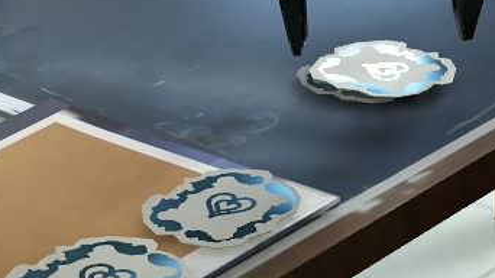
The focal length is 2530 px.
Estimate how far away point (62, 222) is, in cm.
95.2
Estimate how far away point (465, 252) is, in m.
2.290
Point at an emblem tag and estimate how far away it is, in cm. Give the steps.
Location: (410, 74)
Opposite edges: (309, 68), (455, 68)
Size in the image = 455 - 309 = 146 px
True size ~ 6.1 cm
Distance = focal length * true size / size in the image = 2530 * 6.1 / 146 = 105.7 cm
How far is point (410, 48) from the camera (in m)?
1.091
